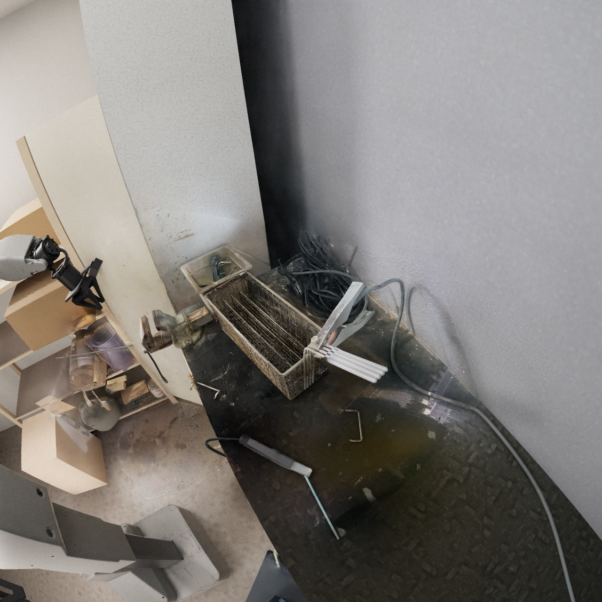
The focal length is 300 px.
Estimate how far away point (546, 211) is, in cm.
37.2
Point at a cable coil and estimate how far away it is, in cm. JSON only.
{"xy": [314, 290], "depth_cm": 95.6}
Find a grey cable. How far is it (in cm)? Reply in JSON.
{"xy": [540, 494], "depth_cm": 46.0}
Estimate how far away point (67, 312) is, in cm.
109.5
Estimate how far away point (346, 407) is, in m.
0.725
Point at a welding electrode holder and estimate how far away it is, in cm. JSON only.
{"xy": [257, 445], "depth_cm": 62.2}
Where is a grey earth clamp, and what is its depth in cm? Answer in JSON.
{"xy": [343, 306], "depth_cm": 62.8}
